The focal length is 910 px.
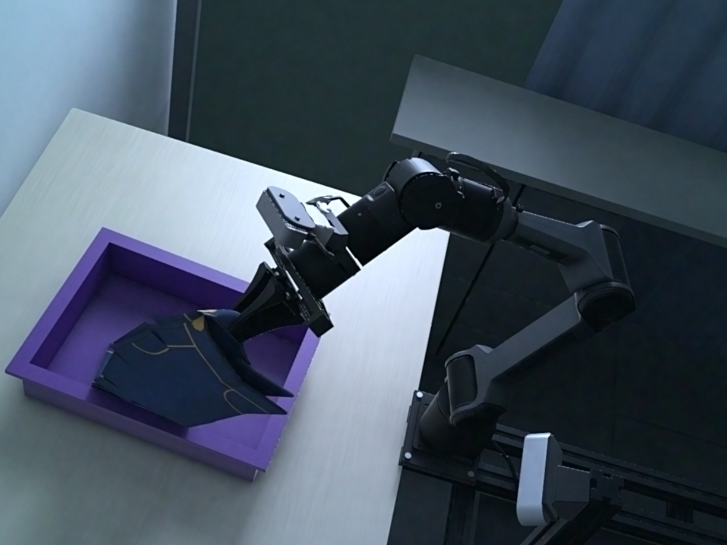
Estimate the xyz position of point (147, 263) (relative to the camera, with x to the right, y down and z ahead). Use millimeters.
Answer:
(-322, -14, 1363)

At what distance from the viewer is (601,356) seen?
2.500m

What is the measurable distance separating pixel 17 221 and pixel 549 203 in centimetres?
100.9

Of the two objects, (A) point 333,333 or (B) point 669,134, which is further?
(B) point 669,134

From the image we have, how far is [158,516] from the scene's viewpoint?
3.927 ft

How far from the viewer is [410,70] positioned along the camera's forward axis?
74.55 inches

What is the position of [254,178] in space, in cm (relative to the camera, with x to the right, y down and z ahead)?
(-19.1, -16.4, 159.8)

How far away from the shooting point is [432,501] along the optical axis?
2.124 meters

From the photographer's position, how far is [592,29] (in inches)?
74.64

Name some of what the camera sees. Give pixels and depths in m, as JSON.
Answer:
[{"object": "denim trousers", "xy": [173, 376], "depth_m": 1.013}]

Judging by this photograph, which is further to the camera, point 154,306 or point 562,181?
point 562,181

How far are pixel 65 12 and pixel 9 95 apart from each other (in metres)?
0.199

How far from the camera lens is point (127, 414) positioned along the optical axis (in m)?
1.190

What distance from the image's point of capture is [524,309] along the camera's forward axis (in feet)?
6.923

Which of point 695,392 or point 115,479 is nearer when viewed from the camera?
point 115,479

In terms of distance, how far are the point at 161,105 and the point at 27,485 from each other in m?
1.288

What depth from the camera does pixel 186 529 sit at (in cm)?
119.4

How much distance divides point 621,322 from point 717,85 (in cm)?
78.5
